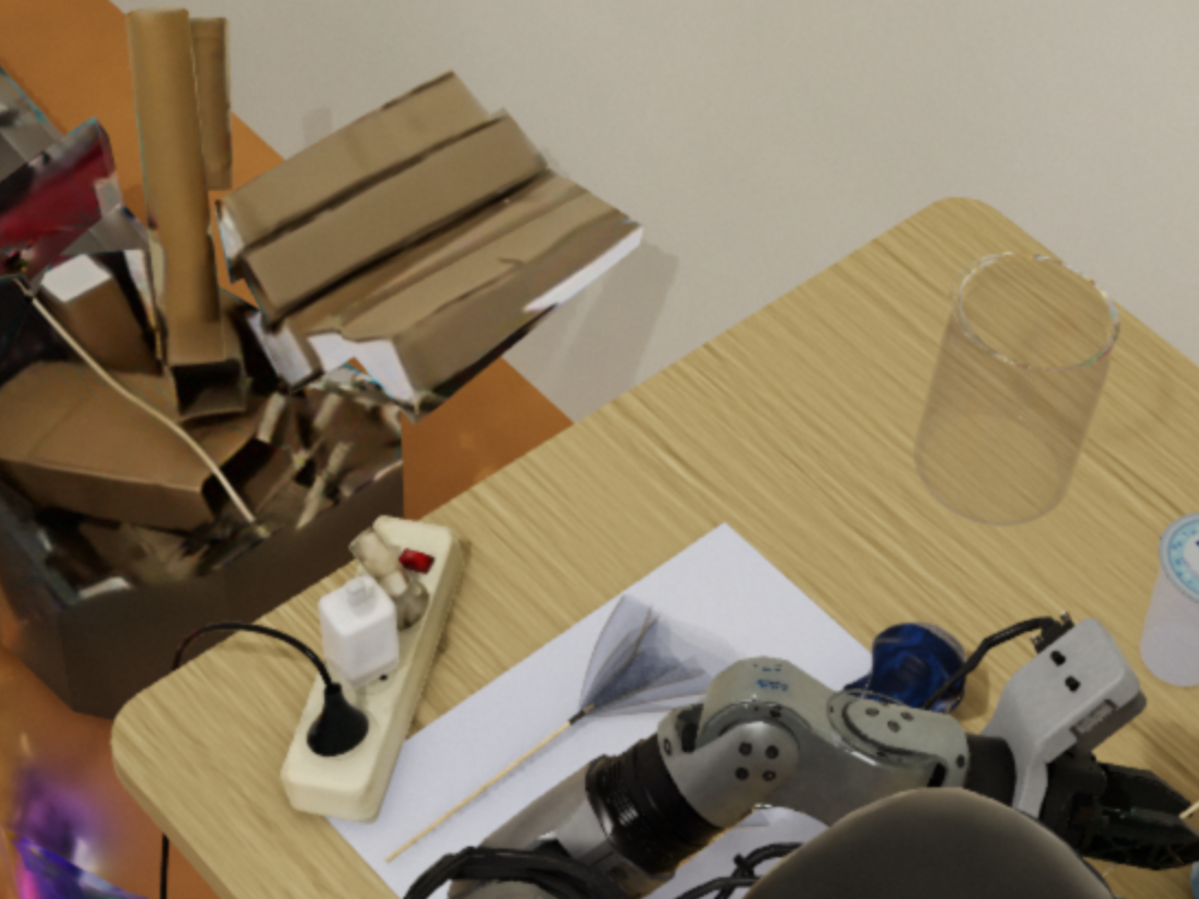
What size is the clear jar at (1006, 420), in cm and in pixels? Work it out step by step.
True size ≈ 17.1 cm
Endpoints: (981, 523), (1047, 258)
Apparent size = √((1047 - 981)² + (523 - 258)²) = 273 px
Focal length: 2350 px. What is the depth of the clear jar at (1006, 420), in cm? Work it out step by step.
Depth = focal length × true size / apparent size = 2350 × 17.1 / 273 = 147.2 cm
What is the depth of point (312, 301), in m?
1.985
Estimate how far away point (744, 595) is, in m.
1.416
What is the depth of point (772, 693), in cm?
104.2
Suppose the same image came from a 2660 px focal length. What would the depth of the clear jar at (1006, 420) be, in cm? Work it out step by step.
Depth = focal length × true size / apparent size = 2660 × 17.1 / 273 = 166.6 cm
